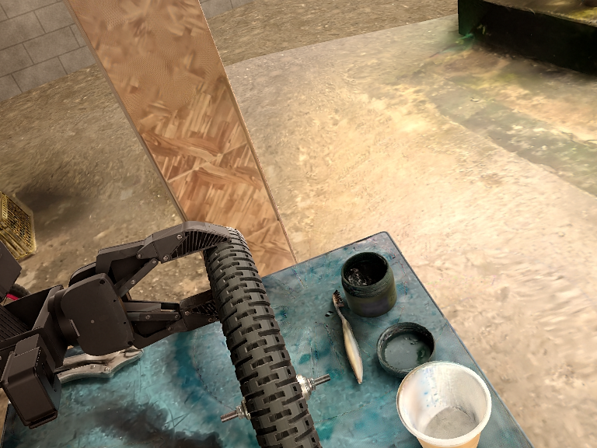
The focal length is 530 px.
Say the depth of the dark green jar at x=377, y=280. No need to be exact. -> Approximately 3 feet
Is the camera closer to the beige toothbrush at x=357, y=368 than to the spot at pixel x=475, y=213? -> Yes
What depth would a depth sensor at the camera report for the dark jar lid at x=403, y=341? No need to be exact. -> Approximately 3 feet
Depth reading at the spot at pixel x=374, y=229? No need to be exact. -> Approximately 7 feet
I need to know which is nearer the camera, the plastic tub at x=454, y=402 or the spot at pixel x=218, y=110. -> The plastic tub at x=454, y=402
